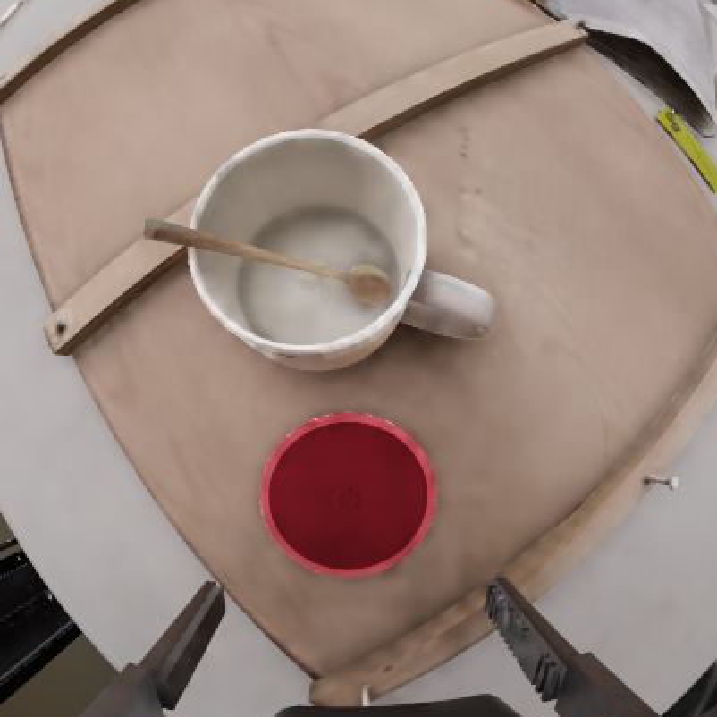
Operator: Let me know the depth of the crumpled grey paper @ (649,0).
Robot: 22.3 cm
Operator: How far is pixel (530,142) from me, looking through this camera?
Robot: 21.5 cm
Operator: How far does the red disc @ (365,476) lie from the point of view of this shot?
Robot: 19.9 cm
Operator: From the camera, how far is pixel (315,308)?
Robot: 19.9 cm
Operator: Checking: how far is the light brown spoon @ (363,281) from my camera right now?
Robot: 18.8 cm
Operator: Please report the distance between the lens and pixel (419,515).
Robot: 19.8 cm
